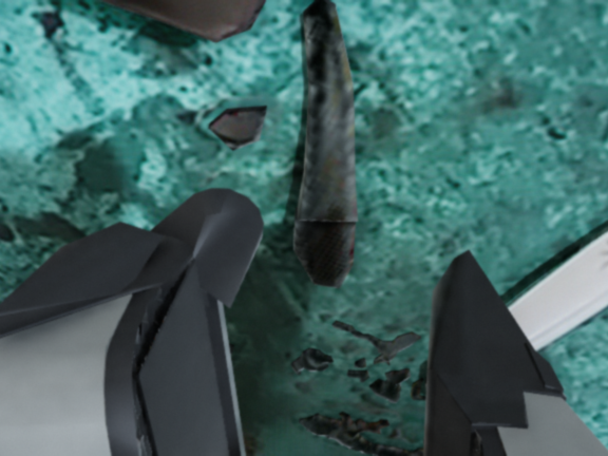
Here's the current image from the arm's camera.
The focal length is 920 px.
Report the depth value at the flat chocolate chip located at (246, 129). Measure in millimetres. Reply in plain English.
The z-distance from the camera to the flat chocolate chip located at (246, 129) is 150 millimetres.
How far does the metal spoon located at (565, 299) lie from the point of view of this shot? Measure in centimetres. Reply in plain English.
From the viewpoint of this photo, the metal spoon located at (565, 299) is 17.1 centimetres away.
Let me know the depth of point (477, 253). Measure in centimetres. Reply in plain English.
Measured from the camera, point (477, 253) is 16.9 centimetres away.
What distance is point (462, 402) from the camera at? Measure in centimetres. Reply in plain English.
Point (462, 402) sits 10.3 centimetres from the camera.
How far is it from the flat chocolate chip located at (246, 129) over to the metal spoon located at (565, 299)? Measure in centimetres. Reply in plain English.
Straight-line distance, the flat chocolate chip located at (246, 129) to the metal spoon located at (565, 299): 6.8 centimetres.
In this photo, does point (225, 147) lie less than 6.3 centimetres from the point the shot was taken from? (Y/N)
N
